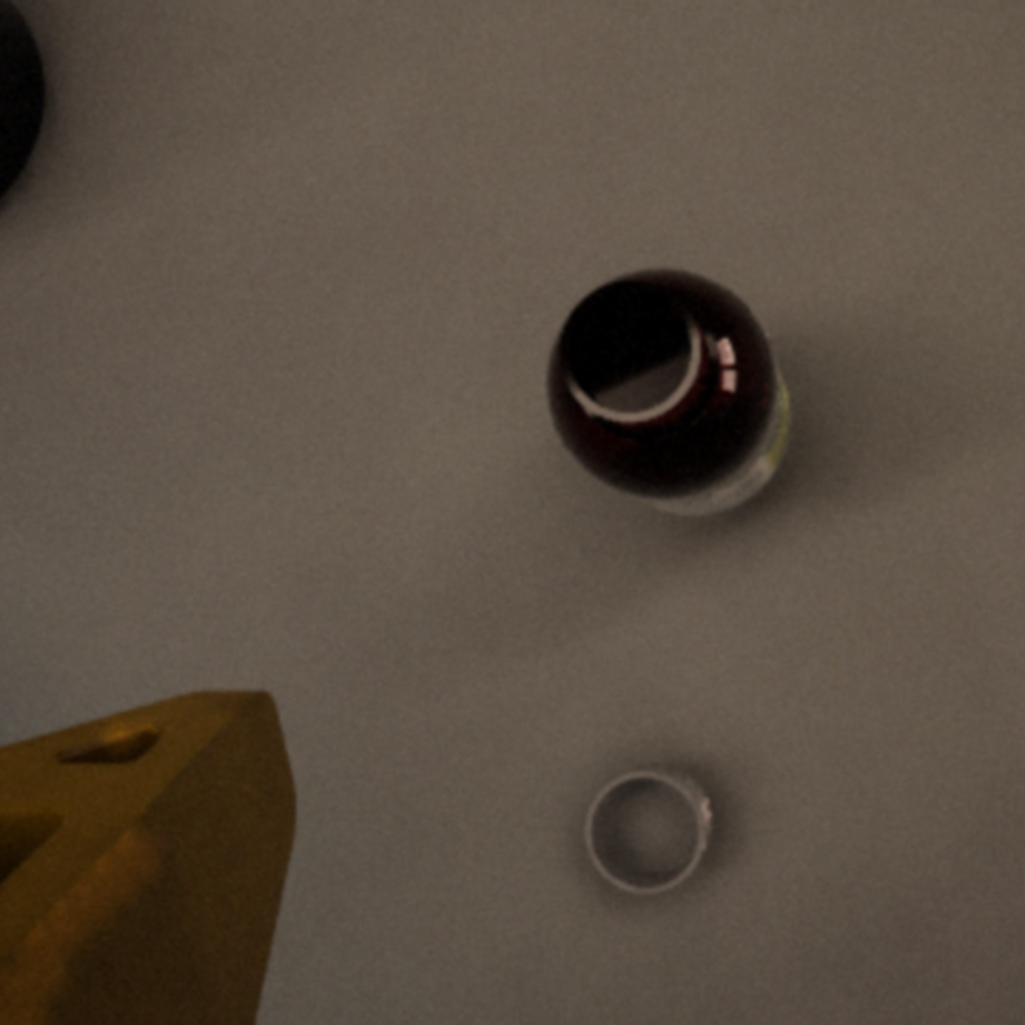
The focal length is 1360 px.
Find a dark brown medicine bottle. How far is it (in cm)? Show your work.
Location: (693, 437)
Edges: (555, 432), (777, 358)
Span in the image = sqrt((777 - 555)^2 + (432 - 358)^2) = 234 px
True span: about 4.7 cm
Depth = focal length * true span / span in the image = 1360 * 4.7 / 234 = 27.3 cm
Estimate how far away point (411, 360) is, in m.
0.368
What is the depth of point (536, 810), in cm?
35.7
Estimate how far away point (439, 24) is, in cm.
37.2
